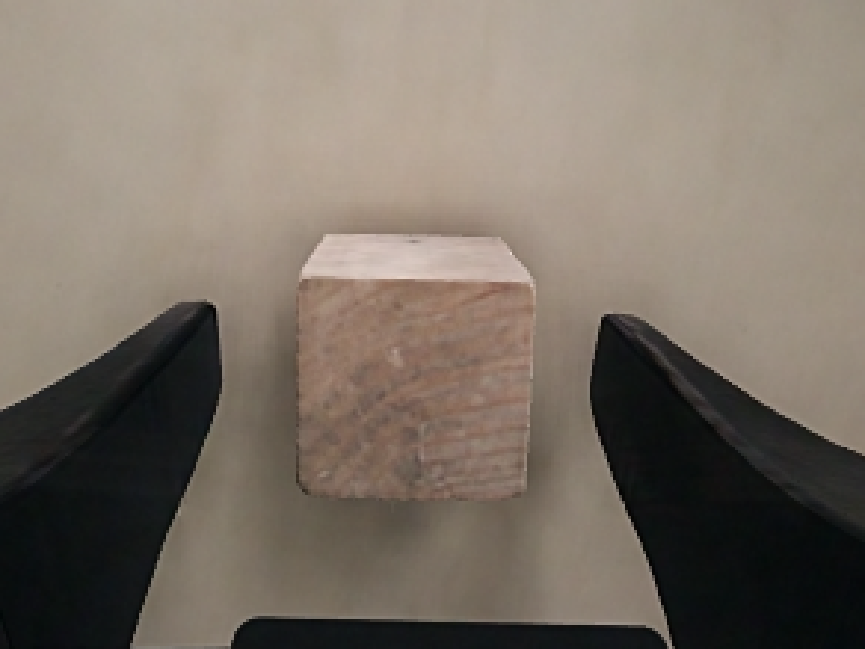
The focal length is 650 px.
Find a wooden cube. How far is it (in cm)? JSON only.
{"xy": [416, 410], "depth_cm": 10.5}
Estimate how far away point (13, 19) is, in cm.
13.4
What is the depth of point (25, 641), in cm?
6.4
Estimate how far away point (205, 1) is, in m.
0.13
